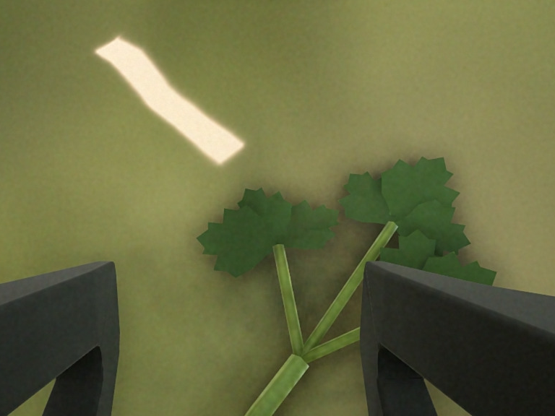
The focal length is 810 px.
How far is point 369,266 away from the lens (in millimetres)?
112

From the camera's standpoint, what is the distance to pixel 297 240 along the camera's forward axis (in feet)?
0.49

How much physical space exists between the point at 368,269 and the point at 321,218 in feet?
0.13

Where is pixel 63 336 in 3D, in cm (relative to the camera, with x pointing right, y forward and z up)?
(-2.3, 8.5, -1.4)

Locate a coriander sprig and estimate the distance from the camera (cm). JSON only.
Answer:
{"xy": [425, 216], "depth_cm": 15.3}

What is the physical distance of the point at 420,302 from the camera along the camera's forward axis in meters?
0.09

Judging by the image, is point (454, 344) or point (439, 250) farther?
point (439, 250)

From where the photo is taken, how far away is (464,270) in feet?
0.47

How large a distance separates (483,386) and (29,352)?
40 mm

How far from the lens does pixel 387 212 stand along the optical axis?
15.5 cm

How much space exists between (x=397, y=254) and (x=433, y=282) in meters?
0.06

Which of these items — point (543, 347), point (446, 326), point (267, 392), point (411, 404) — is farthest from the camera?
point (267, 392)

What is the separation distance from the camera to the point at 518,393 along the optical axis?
2.35 inches

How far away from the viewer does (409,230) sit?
152 millimetres

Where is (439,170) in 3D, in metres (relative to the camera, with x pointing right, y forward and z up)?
(0.031, 0.157, 0.007)

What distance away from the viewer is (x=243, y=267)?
149 mm

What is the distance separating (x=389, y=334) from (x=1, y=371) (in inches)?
1.91

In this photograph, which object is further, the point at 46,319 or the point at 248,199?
the point at 248,199
